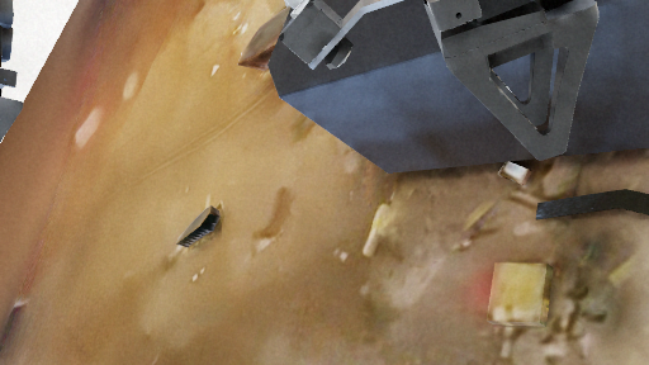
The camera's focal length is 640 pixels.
From the lens, the point at <110, 147> is about 2045 millimeters away.
From the look of it, the yellow block at <533, 285> is 675 millimeters from the camera.
The vector from the yellow block at <533, 285> to the small rectangular block at <508, 167> has a length of 165 millimeters.
